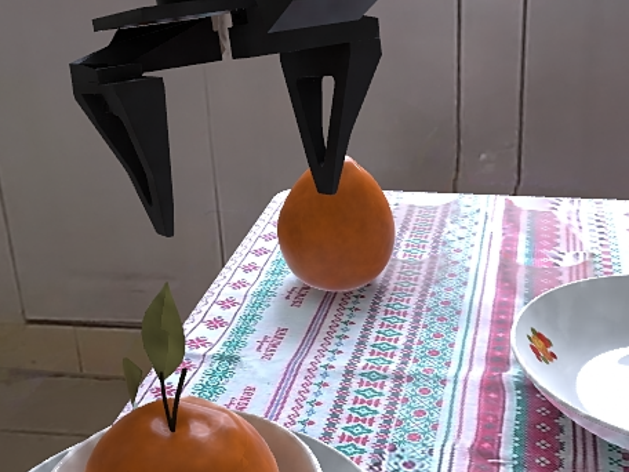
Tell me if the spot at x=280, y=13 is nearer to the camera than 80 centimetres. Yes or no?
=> Yes
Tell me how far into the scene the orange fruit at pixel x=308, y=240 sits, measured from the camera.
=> 59.4 centimetres.
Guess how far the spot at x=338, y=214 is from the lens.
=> Around 58.9 centimetres.
